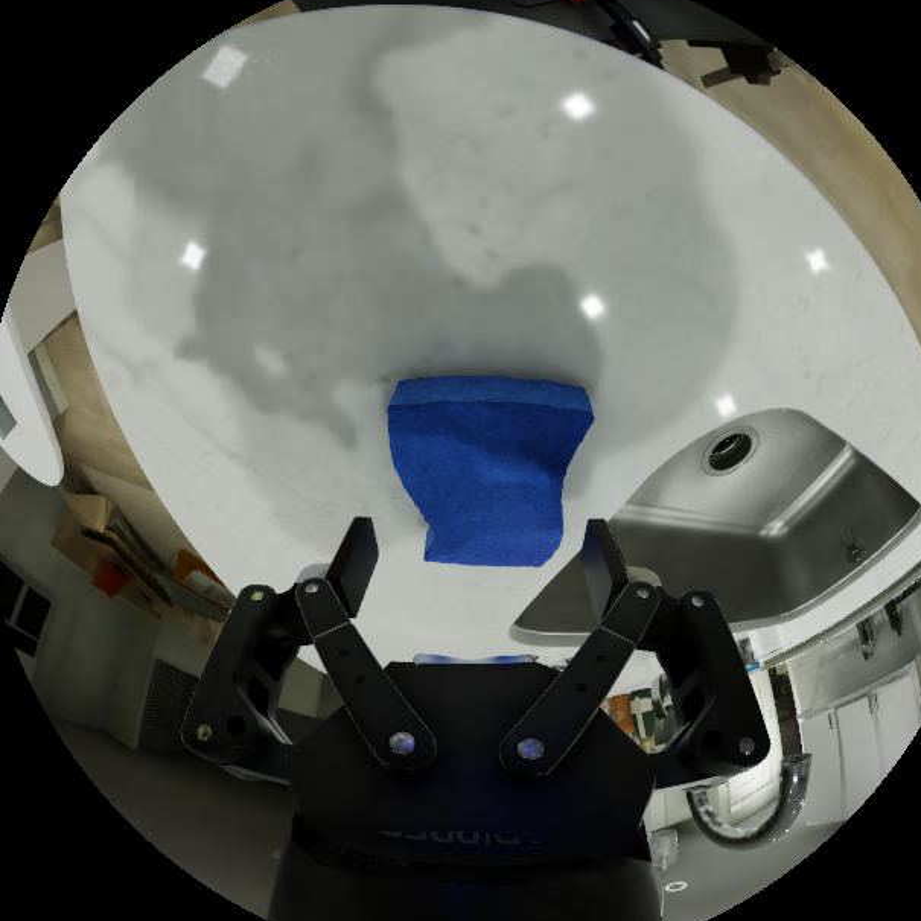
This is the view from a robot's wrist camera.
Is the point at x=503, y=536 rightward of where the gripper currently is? yes
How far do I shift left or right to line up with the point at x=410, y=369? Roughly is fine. left by 1 inch
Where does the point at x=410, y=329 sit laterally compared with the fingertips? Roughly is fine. left by 1 inch
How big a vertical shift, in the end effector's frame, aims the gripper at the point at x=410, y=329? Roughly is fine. up by 3 inches
